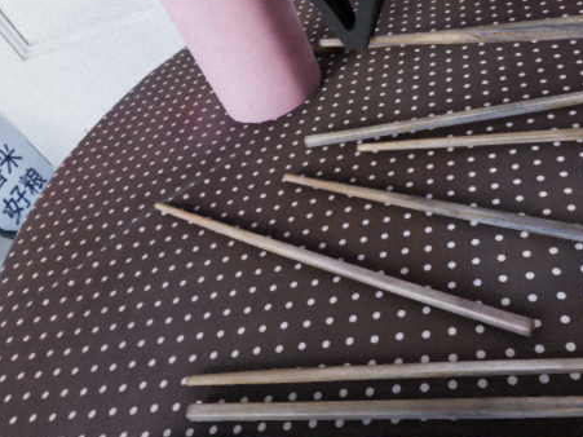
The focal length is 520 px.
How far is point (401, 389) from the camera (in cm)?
22.0
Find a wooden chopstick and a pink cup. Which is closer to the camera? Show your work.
Wooden chopstick: at (582, 27), depth: about 26.4 cm
Pink cup: at (241, 14), depth: about 34.0 cm
Compare the depths: 26.4 < 34.0
Closer to the camera: wooden chopstick
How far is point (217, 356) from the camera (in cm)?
26.0
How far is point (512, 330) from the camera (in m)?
0.222
